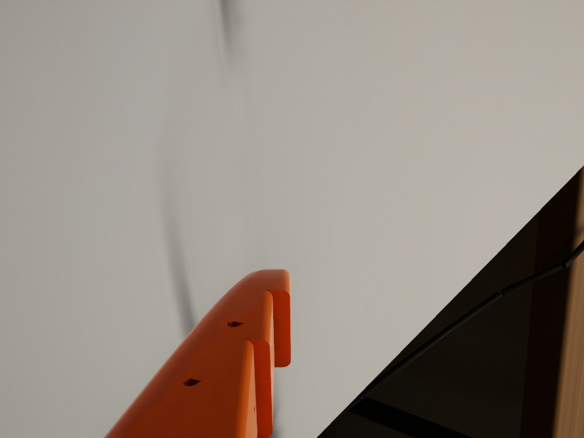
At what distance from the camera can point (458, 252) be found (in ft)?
0.948

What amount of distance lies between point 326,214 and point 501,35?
121 mm

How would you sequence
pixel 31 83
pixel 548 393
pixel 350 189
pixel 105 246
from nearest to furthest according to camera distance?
pixel 31 83 → pixel 105 246 → pixel 350 189 → pixel 548 393

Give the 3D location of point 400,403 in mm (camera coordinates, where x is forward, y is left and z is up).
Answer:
(1587, -228, -386)

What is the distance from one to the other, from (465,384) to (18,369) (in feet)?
4.648

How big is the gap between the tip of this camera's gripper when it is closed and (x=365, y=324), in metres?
0.143

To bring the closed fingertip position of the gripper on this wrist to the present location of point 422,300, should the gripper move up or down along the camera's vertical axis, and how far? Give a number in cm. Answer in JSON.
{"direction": "down", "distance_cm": 2.1}

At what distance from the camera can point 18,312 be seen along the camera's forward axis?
5.12 inches

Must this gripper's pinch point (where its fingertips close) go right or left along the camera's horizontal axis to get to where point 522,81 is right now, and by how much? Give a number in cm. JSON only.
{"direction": "right", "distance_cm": 8.0}

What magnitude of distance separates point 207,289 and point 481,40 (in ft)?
0.493

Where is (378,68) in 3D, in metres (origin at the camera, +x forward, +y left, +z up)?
(0.212, -0.024, 0.042)

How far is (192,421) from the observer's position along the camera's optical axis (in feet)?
0.219

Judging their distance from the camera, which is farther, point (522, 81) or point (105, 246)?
point (522, 81)

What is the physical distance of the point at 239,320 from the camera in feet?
0.264

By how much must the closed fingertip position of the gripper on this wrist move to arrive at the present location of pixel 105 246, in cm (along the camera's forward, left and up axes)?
(4.5, 4.8, 0.3)

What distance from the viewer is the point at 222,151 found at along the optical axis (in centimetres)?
16.5

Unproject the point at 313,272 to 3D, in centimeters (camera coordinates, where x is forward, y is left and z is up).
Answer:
(20.6, -0.6, -1.4)

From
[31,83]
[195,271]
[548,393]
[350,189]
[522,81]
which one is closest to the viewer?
[31,83]

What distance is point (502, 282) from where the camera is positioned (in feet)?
4.363

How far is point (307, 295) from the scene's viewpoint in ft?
0.675

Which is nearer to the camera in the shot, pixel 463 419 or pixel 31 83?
pixel 31 83

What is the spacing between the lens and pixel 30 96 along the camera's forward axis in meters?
0.123

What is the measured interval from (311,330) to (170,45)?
3.80 inches

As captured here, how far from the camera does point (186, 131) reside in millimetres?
154

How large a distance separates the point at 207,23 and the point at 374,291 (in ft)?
0.373

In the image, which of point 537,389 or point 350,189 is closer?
point 350,189

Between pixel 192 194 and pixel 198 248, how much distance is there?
1.3cm
